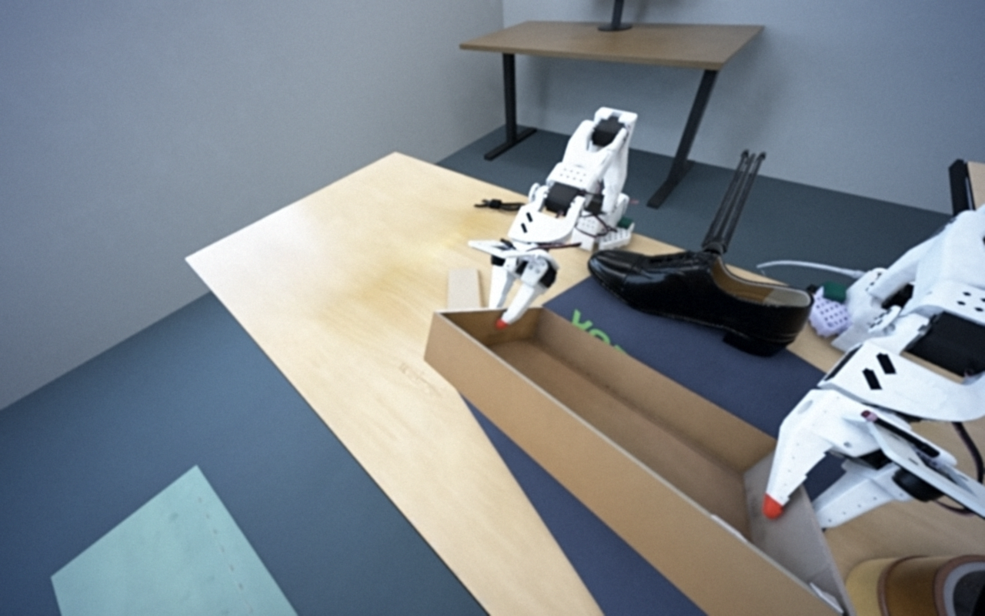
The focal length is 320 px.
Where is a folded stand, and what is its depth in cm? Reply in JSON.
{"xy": [710, 244], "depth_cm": 51.5}
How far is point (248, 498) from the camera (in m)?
1.04
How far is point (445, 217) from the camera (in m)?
0.70
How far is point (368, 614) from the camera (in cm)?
83.6
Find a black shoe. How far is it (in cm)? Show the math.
Location: (658, 289)
Opposite edges: (686, 321), (712, 254)
Size in pixels = sqrt((712 - 686)^2 + (321 - 254)^2) = 72 px
Actual size ≈ 9.8 cm
Distance = focal length * actual size / size in pixels = 320 * 9.8 / 72 = 43.6 cm
